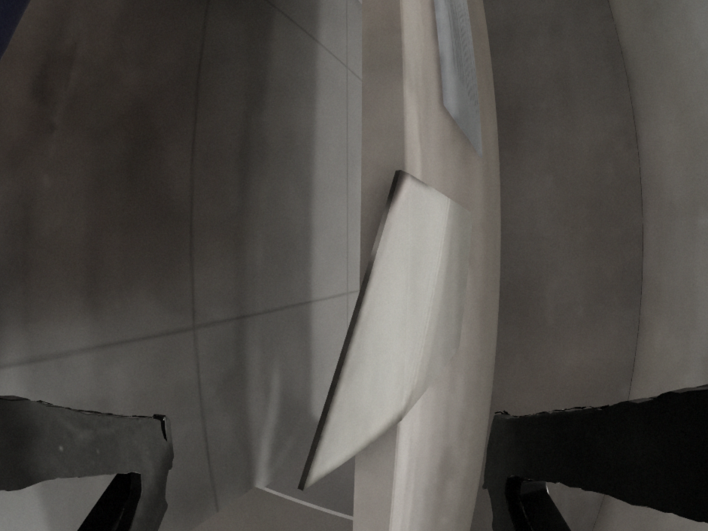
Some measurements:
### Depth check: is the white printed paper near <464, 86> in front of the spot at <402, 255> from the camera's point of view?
no

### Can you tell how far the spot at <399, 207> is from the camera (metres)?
Roughly 0.103 metres.

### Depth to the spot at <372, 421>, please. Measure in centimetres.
The spot at <372, 421> sits about 9.5 centimetres away.

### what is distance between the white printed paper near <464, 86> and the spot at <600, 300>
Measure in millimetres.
408 millimetres

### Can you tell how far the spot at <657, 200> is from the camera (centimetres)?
It's 37.8 centimetres away.

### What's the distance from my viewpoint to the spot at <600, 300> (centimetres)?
47.2 centimetres or so.

